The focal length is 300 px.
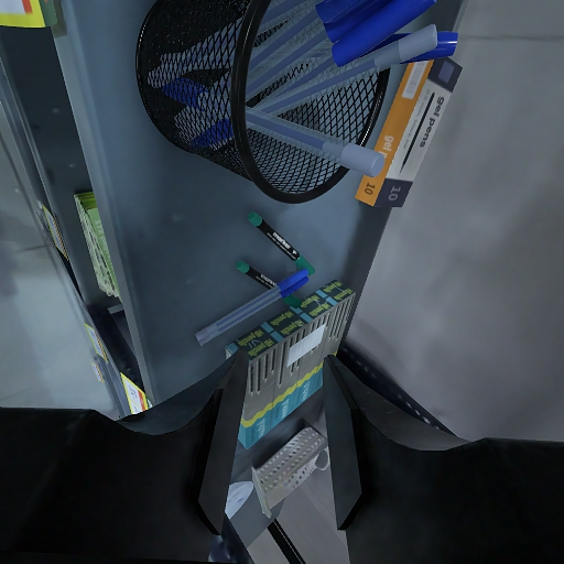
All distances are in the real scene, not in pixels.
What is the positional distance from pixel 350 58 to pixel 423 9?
29 mm

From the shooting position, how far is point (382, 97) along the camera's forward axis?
0.149 metres

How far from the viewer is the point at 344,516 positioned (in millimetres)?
93

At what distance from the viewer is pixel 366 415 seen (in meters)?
0.079

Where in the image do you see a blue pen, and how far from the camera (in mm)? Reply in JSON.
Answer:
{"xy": [344, 76], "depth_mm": 127}

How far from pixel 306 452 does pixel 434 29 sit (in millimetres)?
721

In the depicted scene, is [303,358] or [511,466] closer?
[511,466]

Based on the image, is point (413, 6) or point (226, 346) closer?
point (413, 6)

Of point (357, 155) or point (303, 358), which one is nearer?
point (357, 155)

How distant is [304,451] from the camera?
2.173 feet

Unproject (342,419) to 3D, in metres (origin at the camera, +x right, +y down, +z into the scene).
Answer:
(0.019, 0.044, 0.097)

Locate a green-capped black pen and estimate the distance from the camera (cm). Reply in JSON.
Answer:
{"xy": [243, 269], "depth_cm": 28.2}

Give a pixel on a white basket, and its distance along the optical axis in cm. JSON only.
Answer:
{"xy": [269, 480], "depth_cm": 60.2}

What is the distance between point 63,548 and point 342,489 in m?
0.087

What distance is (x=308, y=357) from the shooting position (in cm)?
44.3

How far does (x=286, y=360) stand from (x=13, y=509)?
379mm

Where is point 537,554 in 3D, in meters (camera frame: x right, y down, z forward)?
(0.023, 0.024, 0.027)

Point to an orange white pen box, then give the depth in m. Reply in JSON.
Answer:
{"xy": [407, 140], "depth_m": 0.330}

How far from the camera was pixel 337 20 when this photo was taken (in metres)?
0.118

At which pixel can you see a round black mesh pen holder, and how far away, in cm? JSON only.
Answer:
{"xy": [160, 18], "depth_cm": 13.7}

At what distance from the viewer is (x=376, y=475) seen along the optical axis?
2.78 inches

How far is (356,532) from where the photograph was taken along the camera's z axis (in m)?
0.090
